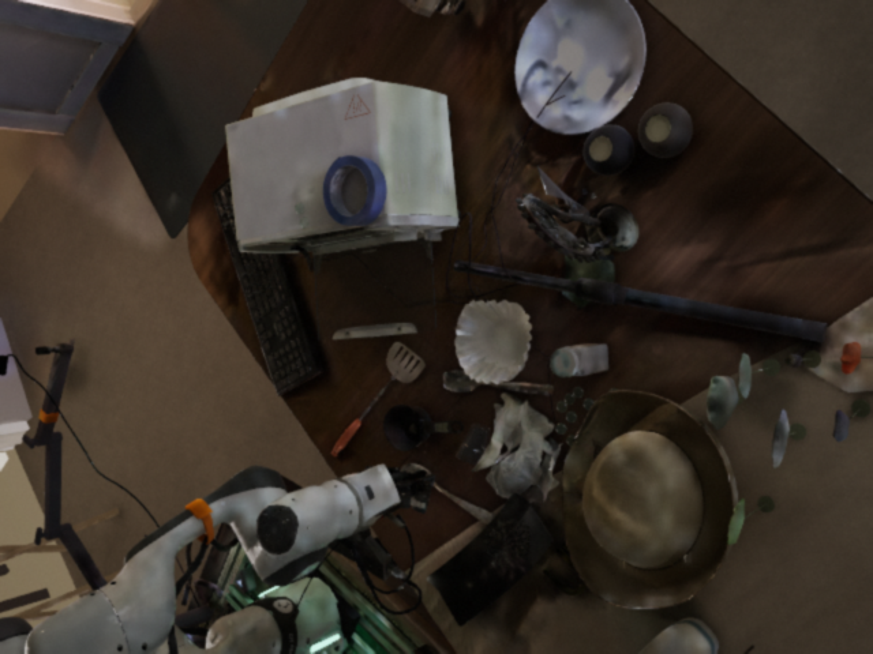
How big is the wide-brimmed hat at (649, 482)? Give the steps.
True size ≈ 31.4 cm
Opposite edges: (649, 394), (649, 609)
Apparent size = 609 - 394 = 215 px
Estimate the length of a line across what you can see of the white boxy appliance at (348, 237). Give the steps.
True size ≈ 45.4 cm
Opposite edges: (334, 83), (358, 337)
Apparent size = sqrt((358 - 334)^2 + (337 - 83)^2) = 255 px
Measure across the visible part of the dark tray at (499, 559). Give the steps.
True size ≈ 10.3 cm
Opposite edges: (471, 541), (514, 584)
Apparent size = sqrt((514 - 471)^2 + (584 - 541)^2) = 61 px
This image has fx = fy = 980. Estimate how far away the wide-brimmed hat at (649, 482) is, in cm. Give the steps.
Depth = focal length * true size / apparent size = 980 * 31.4 / 215 = 143.1 cm
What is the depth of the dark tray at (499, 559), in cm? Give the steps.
Depth = focal length * true size / apparent size = 980 * 10.3 / 61 = 165.5 cm
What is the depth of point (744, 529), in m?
1.402
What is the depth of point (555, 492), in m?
1.584
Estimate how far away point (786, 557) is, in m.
1.368
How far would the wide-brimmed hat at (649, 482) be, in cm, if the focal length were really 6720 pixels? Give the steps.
Depth = focal length * true size / apparent size = 6720 * 31.4 / 215 = 981.4 cm
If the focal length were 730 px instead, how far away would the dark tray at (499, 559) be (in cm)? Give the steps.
Depth = focal length * true size / apparent size = 730 * 10.3 / 61 = 123.3 cm
